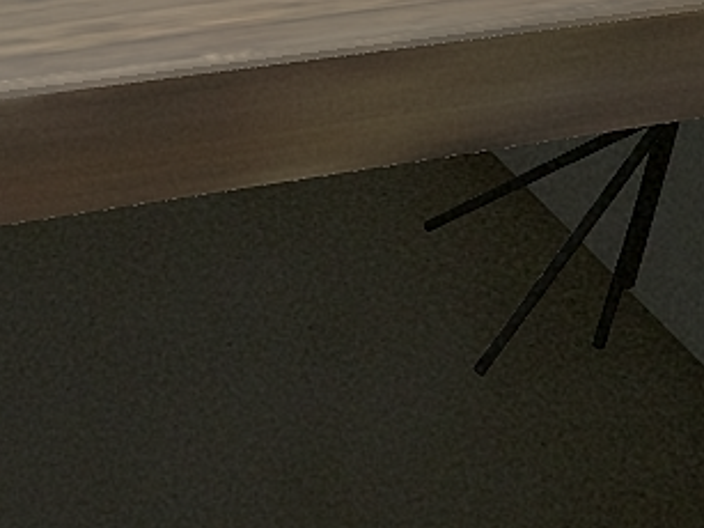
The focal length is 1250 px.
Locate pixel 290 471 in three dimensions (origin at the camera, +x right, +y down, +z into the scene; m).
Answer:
(-0.068, 0.226, 1.354)

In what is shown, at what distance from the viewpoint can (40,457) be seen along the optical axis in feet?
4.370

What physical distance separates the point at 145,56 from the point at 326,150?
0.120 feet

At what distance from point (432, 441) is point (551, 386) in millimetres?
185

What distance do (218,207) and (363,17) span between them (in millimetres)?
1570

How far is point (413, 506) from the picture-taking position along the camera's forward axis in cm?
133.0

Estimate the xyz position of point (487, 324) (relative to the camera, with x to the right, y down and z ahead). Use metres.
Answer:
(0.169, 0.077, 1.606)

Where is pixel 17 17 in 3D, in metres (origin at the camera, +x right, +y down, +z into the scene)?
(-0.057, -0.042, 0.210)

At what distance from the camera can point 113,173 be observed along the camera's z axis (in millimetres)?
204

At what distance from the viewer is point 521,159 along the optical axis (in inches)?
74.70

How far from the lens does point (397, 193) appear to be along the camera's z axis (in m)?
1.849

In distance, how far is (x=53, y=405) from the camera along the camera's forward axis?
140.4cm

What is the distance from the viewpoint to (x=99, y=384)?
1.441 meters

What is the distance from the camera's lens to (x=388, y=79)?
216mm

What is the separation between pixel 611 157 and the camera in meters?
1.693
